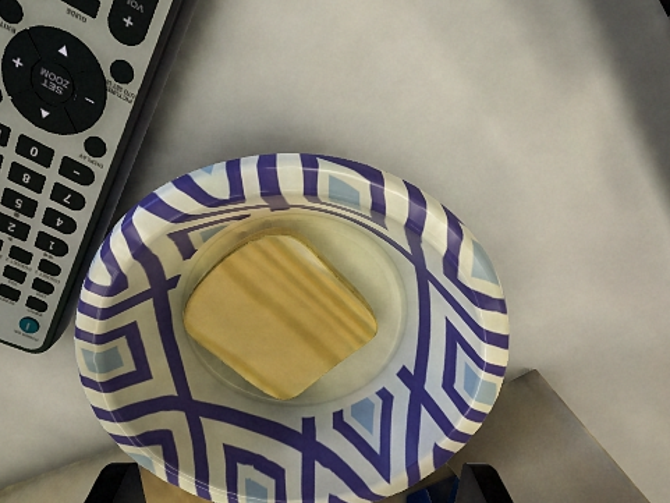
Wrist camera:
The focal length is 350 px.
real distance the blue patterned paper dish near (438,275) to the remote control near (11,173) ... 14.5 cm.
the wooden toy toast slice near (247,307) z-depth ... 14.1 cm.
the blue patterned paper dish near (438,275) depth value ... 12.5 cm.
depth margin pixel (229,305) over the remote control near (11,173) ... 4.1 cm.
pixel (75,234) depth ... 11.0 cm.
